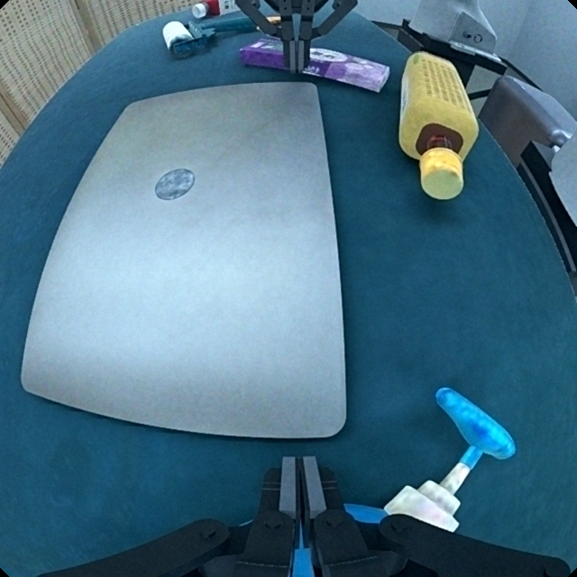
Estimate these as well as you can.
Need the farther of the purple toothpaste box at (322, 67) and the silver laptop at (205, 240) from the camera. purple toothpaste box
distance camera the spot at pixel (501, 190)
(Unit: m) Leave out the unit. 0.194
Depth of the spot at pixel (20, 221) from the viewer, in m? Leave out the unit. 0.188
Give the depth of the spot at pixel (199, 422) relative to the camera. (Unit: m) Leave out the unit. 0.117
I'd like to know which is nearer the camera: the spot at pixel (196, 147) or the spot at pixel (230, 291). spot at pixel (230, 291)
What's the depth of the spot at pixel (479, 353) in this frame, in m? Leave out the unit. 0.141
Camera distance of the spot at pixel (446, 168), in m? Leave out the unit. 0.140
